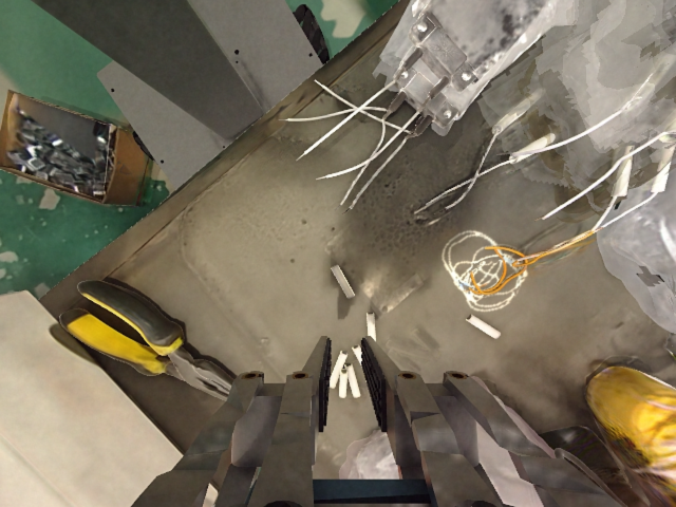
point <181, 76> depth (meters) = 0.404
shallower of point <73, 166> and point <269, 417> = point <269, 417>
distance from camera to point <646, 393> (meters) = 0.189
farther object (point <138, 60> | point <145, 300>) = point <138, 60>
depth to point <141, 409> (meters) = 0.239
